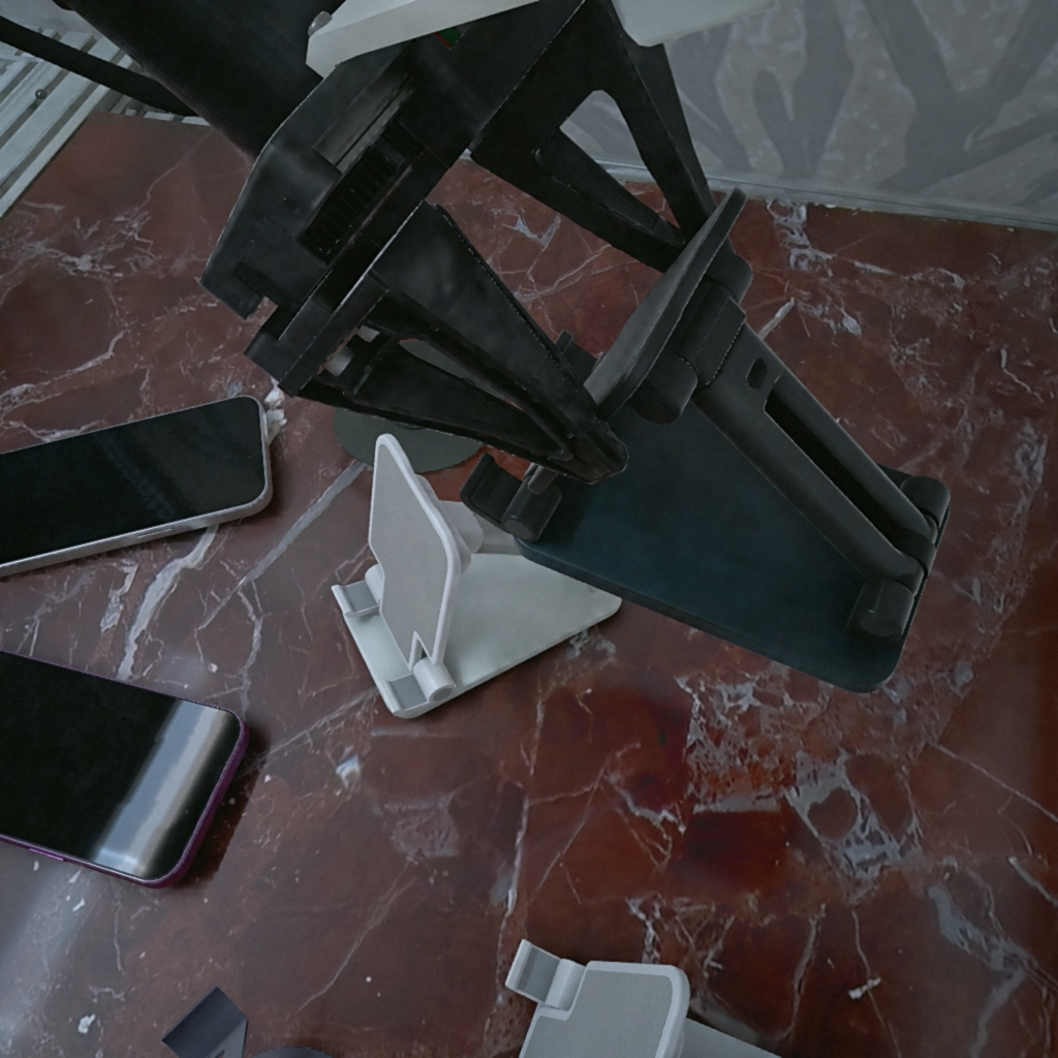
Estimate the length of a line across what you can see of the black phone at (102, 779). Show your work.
Physical size ≈ 7.4 cm
Endpoints: (80, 865), (128, 682)
Size in pixels = √((128 - 80)² + (865 - 682)²) = 189 px
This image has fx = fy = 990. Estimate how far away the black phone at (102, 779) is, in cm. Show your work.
Distance from the camera = focal length · physical size / size in pixels = 990 · 7.4 / 189 = 38.8 cm
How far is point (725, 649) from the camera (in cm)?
40.6
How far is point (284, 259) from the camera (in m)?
0.202
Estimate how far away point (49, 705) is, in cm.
40.6
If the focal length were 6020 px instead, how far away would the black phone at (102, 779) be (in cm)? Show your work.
Distance from the camera = focal length · physical size / size in pixels = 6020 · 7.4 / 189 = 235.7 cm
